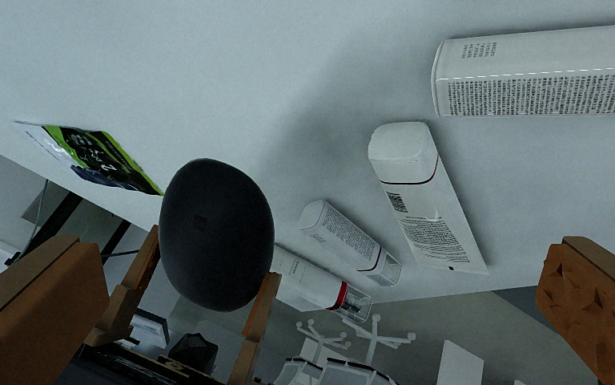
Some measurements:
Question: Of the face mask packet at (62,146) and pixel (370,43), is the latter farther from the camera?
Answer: No

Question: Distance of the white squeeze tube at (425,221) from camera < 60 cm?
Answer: Yes

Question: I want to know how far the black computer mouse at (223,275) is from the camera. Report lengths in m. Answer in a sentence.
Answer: Relative to the camera, the black computer mouse at (223,275) sits at a depth of 0.189 m.

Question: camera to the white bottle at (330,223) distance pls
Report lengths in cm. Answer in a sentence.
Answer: The white bottle at (330,223) is at a depth of 35.0 cm.

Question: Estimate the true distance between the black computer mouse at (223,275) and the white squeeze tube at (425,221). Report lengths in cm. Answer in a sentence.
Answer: The estimated distance from the white squeeze tube at (425,221) to the black computer mouse at (223,275) is 14.9 cm.

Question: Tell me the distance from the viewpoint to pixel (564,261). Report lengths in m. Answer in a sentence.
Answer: The estimated depth of pixel (564,261) from the camera is 0.061 m.

